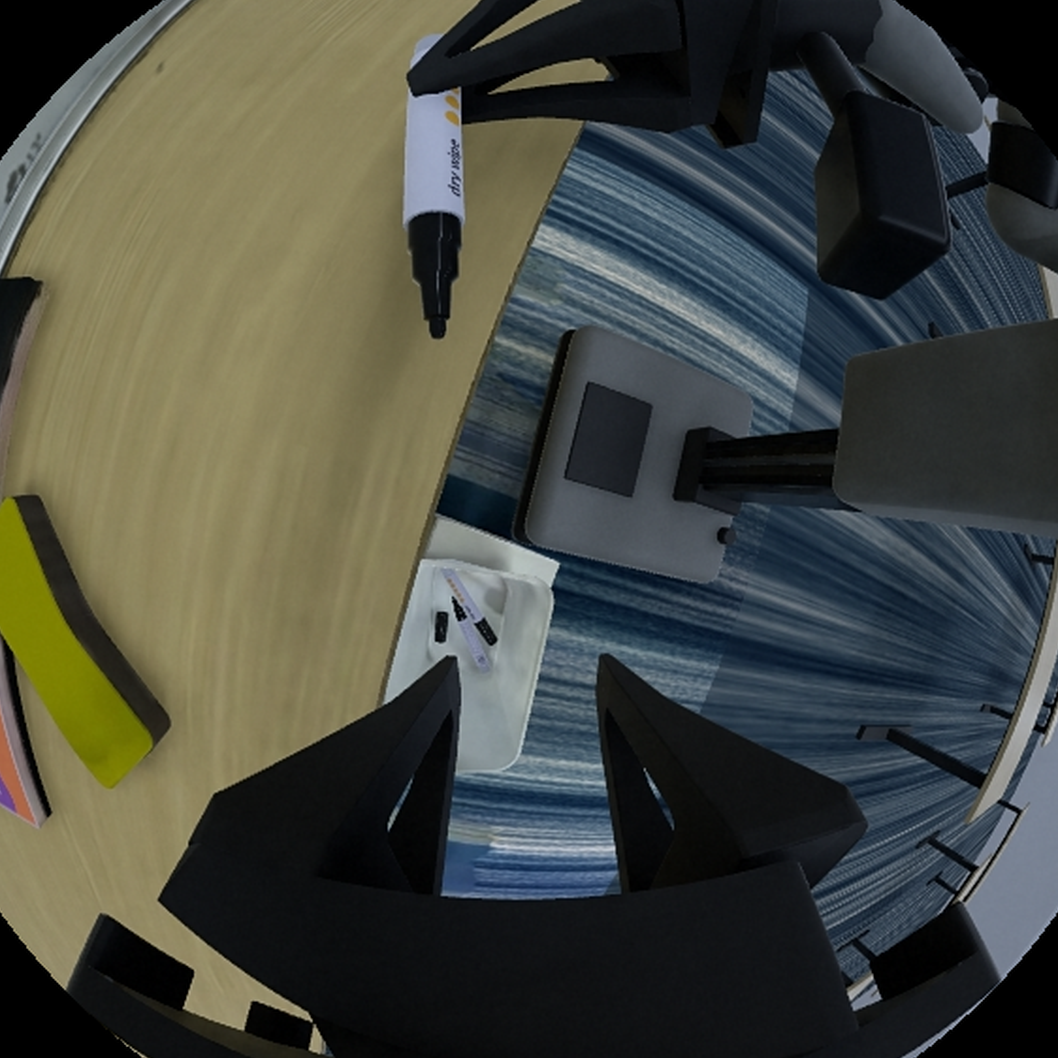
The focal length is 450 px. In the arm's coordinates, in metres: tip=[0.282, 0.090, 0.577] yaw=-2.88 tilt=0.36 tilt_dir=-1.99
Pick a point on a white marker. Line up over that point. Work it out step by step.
White marker: at (432, 113)
Spot straight below the gripper: (440, 521)
Offset right in the image ≈ -0.027 m
Offset up in the image ≈ 0.159 m
Image right, in the arm's axes = (cos(yaw), sin(yaw)) = (cos(-2.88), sin(-2.88)) = (-0.966, -0.259)
Image up, in the arm's axes = (-sin(yaw), cos(yaw)) = (0.259, -0.966)
Move = offset right × image right + offset up × image up = -0.027 × (-0.966, -0.259) + 0.159 × (0.259, -0.966) = (0.067, -0.147) m
Target = tip + move = (0.282, 0.090) + (0.067, -0.147) = (0.349, -0.057) m
Length of the move = √(0.067² + (-0.147)²) = 0.162 m
Lined up before moving (within 0.02 m)? 0.162 ≥ 0.02, so no
